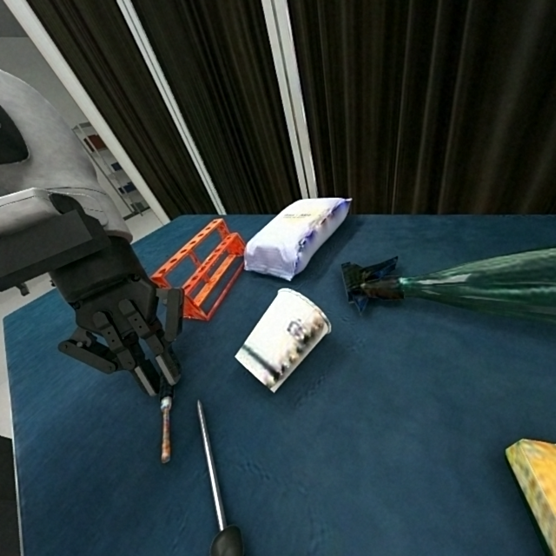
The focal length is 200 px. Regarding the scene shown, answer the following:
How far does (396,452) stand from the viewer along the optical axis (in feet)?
0.507

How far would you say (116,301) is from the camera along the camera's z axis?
0.219 metres

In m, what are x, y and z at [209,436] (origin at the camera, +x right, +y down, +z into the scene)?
(-0.066, 0.153, 0.197)

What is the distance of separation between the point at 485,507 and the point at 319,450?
102mm

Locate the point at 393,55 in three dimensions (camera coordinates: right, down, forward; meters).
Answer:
(0.201, -0.386, 0.355)

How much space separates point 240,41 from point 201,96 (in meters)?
0.255

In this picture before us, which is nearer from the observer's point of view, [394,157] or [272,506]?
[272,506]

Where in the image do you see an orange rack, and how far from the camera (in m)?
(192, 306), 0.312 m

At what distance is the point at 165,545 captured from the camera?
0.150 m

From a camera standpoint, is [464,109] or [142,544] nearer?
[142,544]

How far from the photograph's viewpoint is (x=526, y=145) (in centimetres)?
36.6

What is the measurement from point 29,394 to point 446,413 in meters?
0.528

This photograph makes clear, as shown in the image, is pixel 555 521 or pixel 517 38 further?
pixel 517 38

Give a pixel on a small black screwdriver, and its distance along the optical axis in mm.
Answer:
(165, 396), 220 mm

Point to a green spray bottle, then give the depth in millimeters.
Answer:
[519,294], 171 millimeters

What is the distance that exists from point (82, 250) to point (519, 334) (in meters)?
0.395

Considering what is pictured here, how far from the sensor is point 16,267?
149 mm

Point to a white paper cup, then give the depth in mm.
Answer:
[287, 327], 197 mm

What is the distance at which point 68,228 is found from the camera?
0.509 ft

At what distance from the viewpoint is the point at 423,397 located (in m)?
0.176

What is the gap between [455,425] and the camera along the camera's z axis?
0.516 ft

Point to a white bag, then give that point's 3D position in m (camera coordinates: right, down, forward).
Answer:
[262, 255], at (-0.027, -0.039, 0.360)
